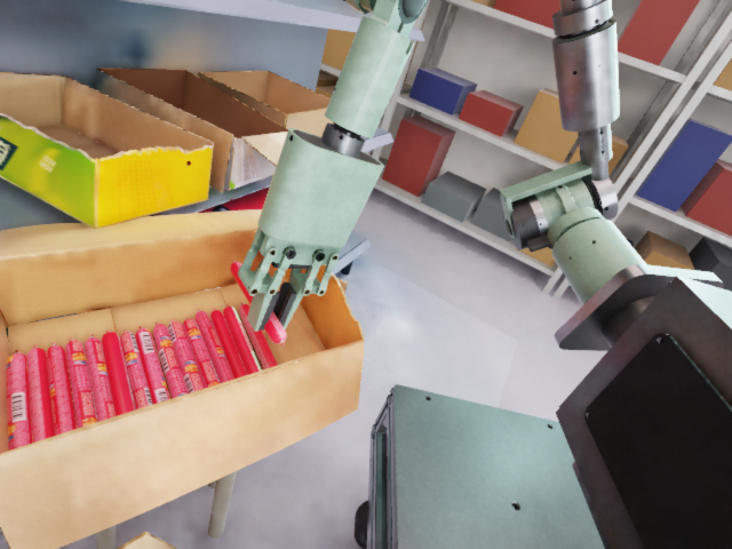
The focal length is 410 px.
Tell which is farther away: the red sausage at column 278, row 335 or the yellow open carton at column 136, row 154.
Answer: The yellow open carton
Estimate how far the spot at pixel column 23, row 132 lies from the yellow open carton at column 136, row 154 in the physical scene.
Answer: 13.5cm
Is the spot at pixel column 681, row 80 more than 70cm from where the picture was taken?
Answer: Yes
So is the spot at pixel column 76, row 420 further from the camera than 22cm, would you say?
Answer: Yes
Give the depth of the spot at pixel column 402, row 137 relative to the camera.
Answer: 202.5cm
Of the spot at pixel column 23, row 132 and the spot at pixel column 424, row 203, which is a longer way from the camera?
Answer: The spot at pixel column 424, row 203
Estimate, in the real 3D scene, the distance from the red sausage at column 278, row 335 to the spot at pixel column 80, row 68.
Answer: 64.7cm
What distance is there between the spot at pixel column 669, row 191 and the spot at pixel column 424, row 203?
Answer: 98.7cm
